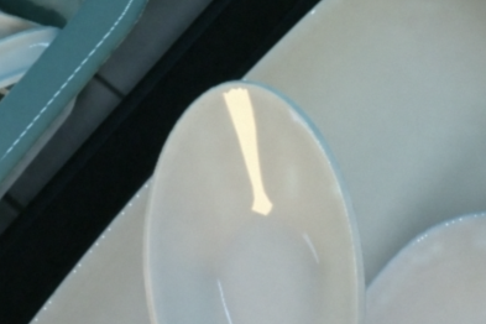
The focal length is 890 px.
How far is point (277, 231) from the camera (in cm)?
16.7
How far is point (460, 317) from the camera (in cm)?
25.5
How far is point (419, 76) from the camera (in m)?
0.28
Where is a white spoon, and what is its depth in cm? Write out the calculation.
Position in the image: (252, 259)
Edges: (143, 240), (361, 240)
Apparent span = 361 - 143 = 218 px
Actual span: about 3.9 cm
Depth = focal length * actual span / apparent span = 890 * 3.9 / 218 = 15.9 cm
